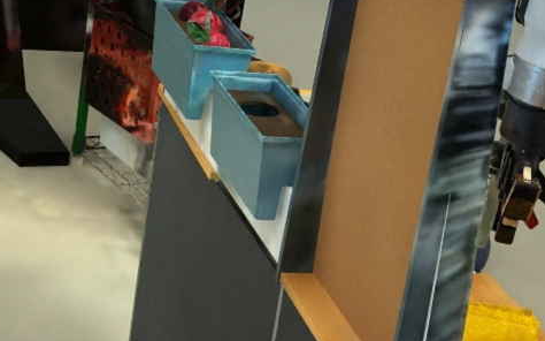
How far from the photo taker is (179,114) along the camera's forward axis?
2.564 m

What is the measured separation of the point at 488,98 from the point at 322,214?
17.02 inches

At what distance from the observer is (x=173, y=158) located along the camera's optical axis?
2600 mm

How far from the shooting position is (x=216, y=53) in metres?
2.380

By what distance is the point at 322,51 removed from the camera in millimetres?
1973

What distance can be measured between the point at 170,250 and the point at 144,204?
3.760 ft

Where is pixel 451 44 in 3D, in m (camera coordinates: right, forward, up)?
(0.183, 1.693, 0.129)

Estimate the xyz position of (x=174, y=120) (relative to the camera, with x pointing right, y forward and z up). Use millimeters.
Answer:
(-155, 2600, 79)

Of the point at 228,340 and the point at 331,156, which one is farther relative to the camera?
the point at 228,340

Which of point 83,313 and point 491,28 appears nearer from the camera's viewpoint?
point 491,28

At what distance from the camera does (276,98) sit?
89.21 inches

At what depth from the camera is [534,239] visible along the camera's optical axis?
12.812 ft

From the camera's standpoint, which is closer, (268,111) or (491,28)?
(491,28)

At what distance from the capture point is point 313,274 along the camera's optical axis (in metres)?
2.082

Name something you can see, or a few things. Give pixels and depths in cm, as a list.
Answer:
- blue planter box (258, 114): 229.7 cm
- red toy beet (219, 27): 251.3 cm

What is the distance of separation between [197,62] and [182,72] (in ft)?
0.202

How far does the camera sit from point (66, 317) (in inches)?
123.91

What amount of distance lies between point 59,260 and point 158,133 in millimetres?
775
